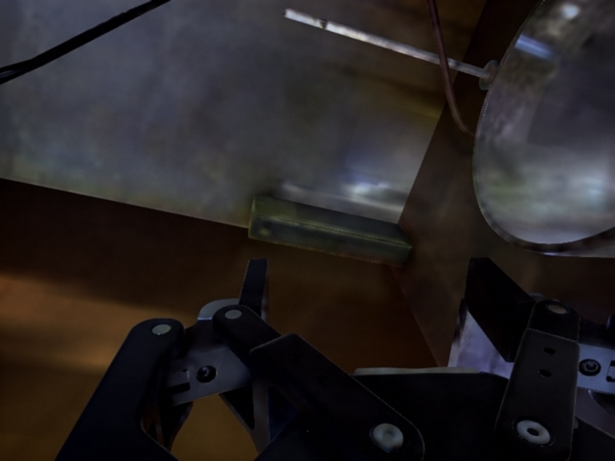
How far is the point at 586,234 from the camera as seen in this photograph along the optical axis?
111mm

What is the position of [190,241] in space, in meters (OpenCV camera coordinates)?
(-0.087, 0.008, 0.314)

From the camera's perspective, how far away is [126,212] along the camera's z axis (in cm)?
32.6

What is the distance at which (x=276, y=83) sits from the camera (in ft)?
1.008

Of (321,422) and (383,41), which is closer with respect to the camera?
(321,422)

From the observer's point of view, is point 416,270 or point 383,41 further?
point 416,270

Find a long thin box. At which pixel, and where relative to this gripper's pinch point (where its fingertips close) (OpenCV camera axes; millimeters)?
(387, 250), offset (39, -1, 152)

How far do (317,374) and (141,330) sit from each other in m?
0.051

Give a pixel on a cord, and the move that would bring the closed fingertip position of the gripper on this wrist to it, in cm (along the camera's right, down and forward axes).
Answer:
(448,80), offset (5.1, -9.5, 4.8)

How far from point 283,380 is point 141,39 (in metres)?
0.279

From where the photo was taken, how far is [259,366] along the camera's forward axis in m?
0.095

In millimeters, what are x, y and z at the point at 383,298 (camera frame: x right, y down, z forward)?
(57, 51, 317)

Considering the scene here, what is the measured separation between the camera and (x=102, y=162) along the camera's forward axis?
1.059 ft

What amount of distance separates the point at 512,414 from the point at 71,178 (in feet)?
1.118

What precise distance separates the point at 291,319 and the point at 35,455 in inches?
5.68

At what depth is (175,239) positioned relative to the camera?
0.311 metres

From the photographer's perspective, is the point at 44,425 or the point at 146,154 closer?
the point at 44,425

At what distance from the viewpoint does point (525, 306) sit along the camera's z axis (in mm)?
128

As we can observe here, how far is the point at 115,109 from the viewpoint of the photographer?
0.306m

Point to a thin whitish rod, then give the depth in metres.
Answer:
(311, 19), 0.241 metres
